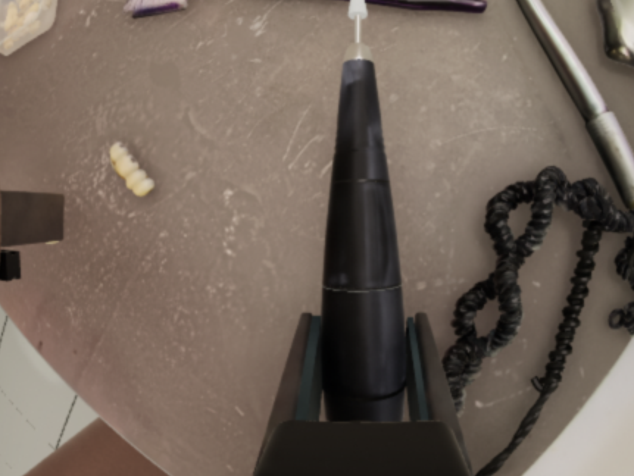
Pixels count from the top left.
The real-world distance between the point at (130, 343) and the beige dental bridge at (143, 185) is approximately 3.4 inches.
distance from the purple toothbrush at (156, 2) to the black rotary handpiece at (368, 253) is roughly 7.1 inches
In the comparison between the purple toothbrush at (156, 2) and the silver rotary handpiece at (564, 60), the closer to the camera is the silver rotary handpiece.
The estimated distance from the black coiled cord at (587, 254) to the point at (562, 63) is 3.7 inches.
In this photo, of the black coiled cord at (587, 254) and the beige dental bridge at (143, 185), the one closer to the camera is the black coiled cord.
The silver rotary handpiece at (564, 60) and the point at (155, 297) are 9.4 inches apart.
From the lens, the black rotary handpiece at (368, 253) is about 4.4 inches away.
The point at (155, 297) sits 7.6 inches from the camera.
